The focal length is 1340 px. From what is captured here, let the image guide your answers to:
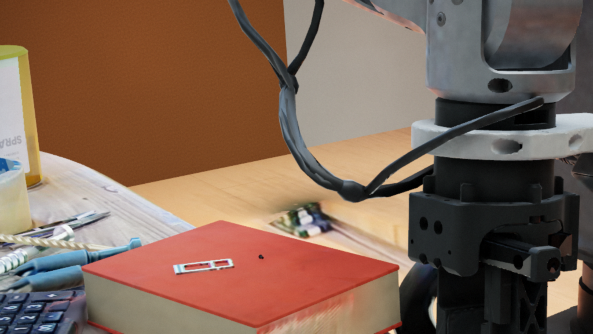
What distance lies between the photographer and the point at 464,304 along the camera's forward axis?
22.54 inches

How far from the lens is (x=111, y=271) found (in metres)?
0.820

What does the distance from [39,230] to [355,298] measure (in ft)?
1.089

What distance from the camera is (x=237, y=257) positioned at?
82.9cm

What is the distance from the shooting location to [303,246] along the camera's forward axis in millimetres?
843

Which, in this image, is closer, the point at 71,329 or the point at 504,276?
the point at 504,276

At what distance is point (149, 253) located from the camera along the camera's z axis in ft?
2.783

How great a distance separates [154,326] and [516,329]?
0.309 meters

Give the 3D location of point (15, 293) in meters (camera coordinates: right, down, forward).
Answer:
(-0.182, 0.082, 0.870)

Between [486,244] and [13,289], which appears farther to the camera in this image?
[13,289]

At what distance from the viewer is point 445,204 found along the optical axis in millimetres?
531

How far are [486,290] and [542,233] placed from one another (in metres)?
0.032

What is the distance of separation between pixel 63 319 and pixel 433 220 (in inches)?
13.76

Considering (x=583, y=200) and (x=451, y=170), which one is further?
(x=583, y=200)

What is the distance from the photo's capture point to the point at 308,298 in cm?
75.3

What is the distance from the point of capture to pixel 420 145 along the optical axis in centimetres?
52.0

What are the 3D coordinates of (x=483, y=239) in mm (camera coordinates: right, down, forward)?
(74, 29, 534)
